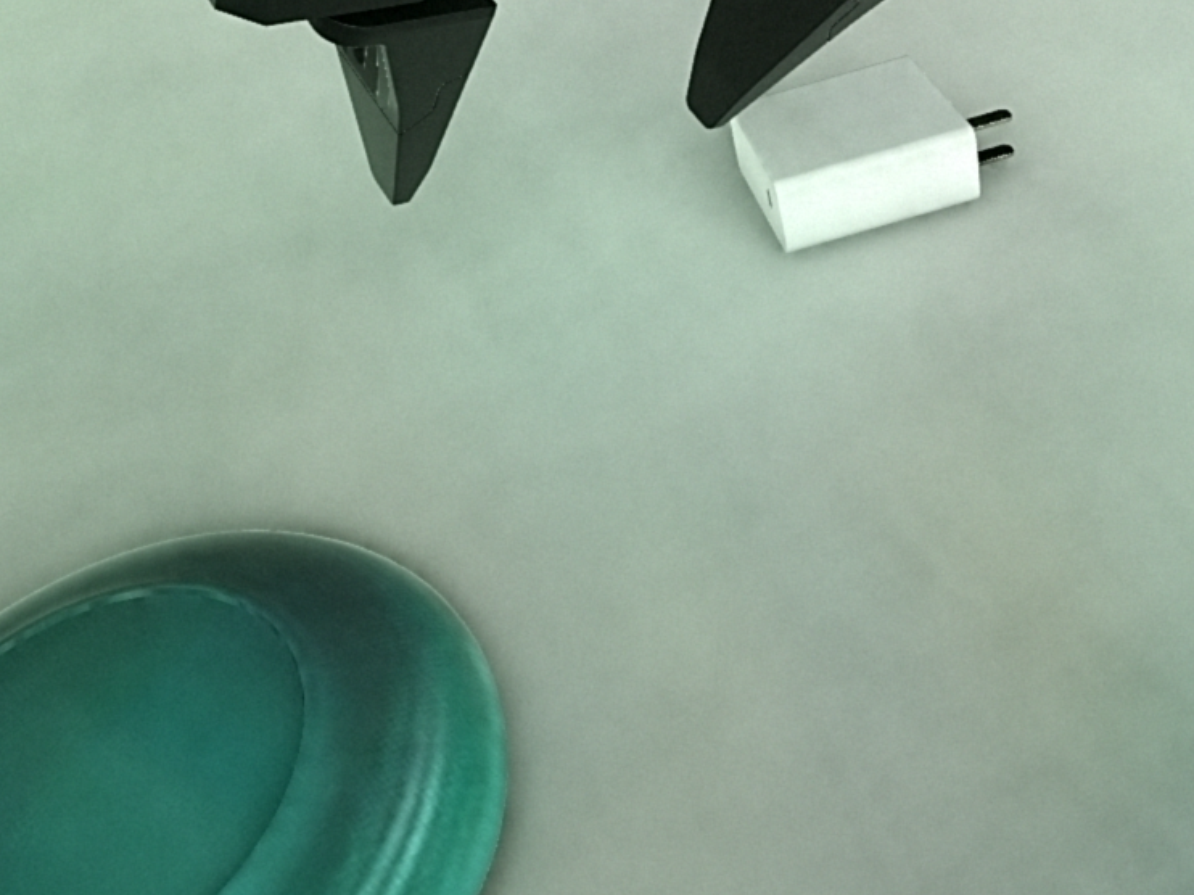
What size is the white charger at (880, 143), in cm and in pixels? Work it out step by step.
Physical size ≈ 8.0 cm
Edge pixels: (748, 182), (1001, 109)
Size in the image = √((1001 − 748)² + (182 − 109)²) = 263 px
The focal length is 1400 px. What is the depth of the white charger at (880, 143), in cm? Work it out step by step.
Distance = focal length × physical size ÷ size in the image = 1400 × 8.0 ÷ 263 = 42.6 cm
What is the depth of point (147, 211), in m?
0.56
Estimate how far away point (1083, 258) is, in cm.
39.6
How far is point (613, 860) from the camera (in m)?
0.28
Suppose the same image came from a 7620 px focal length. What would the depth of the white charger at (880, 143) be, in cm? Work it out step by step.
Distance = focal length × physical size ÷ size in the image = 7620 × 8.0 ÷ 263 = 231.8 cm
